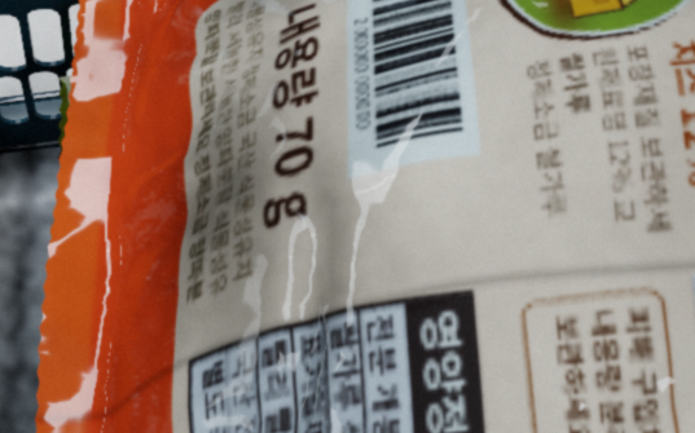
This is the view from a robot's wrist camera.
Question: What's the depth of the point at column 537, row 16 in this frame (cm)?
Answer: 19.7

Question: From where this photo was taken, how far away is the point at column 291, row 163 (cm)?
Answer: 19.6

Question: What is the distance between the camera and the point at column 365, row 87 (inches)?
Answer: 7.8

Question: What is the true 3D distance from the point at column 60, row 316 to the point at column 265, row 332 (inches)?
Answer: 1.8

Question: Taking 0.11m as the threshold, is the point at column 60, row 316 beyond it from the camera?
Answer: Yes.

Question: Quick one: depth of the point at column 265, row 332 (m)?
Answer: 0.186

